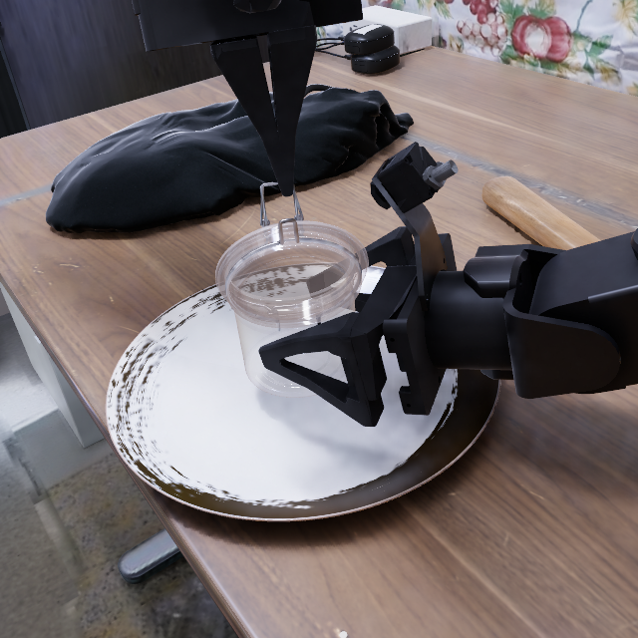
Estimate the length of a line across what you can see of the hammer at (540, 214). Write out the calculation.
Physical size ≈ 3.4 cm
Opposite edges: (527, 234), (549, 203)
Apparent size = √((549 - 527)² + (234 - 203)²) = 38 px
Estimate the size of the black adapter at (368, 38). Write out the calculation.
Physical size ≈ 7.2 cm
Opposite edges: (344, 44), (393, 34)
Apparent size = √((393 - 344)² + (44 - 34)²) = 50 px
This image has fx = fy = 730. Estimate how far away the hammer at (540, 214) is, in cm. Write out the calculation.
Depth = focal length × physical size / apparent size = 730 × 3.4 / 38 = 65.3 cm
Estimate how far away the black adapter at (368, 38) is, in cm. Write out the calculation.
Depth = focal length × physical size / apparent size = 730 × 7.2 / 50 = 105.1 cm
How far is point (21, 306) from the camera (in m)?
0.632
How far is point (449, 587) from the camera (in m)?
0.365
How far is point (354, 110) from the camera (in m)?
0.770
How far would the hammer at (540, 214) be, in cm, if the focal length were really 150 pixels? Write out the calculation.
Depth = focal length × physical size / apparent size = 150 × 3.4 / 38 = 13.4 cm
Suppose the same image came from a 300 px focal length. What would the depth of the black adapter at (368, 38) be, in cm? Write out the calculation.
Depth = focal length × physical size / apparent size = 300 × 7.2 / 50 = 43.2 cm
